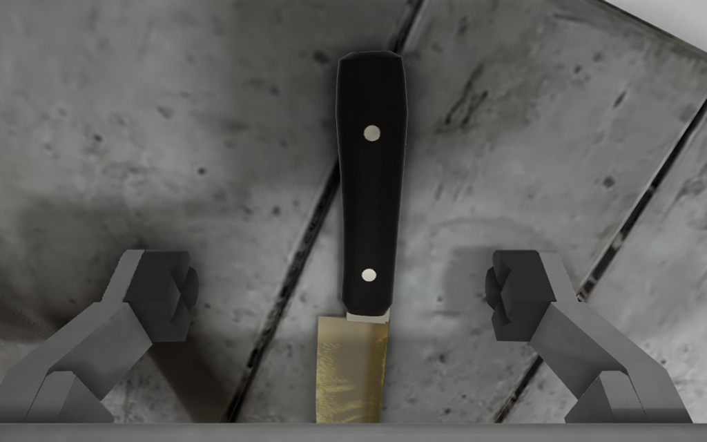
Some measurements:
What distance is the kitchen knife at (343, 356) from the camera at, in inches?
Approx. 5.8 in
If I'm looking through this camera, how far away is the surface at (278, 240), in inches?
Approx. 5.5 in
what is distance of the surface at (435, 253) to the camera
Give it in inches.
Approx. 5.6 in
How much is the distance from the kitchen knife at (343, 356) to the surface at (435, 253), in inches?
Approx. 1.7 in
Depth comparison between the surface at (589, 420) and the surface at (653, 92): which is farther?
The surface at (653, 92)
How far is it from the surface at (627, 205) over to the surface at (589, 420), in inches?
Approx. 2.8 in
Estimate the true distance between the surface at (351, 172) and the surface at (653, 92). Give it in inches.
Approx. 3.4 in
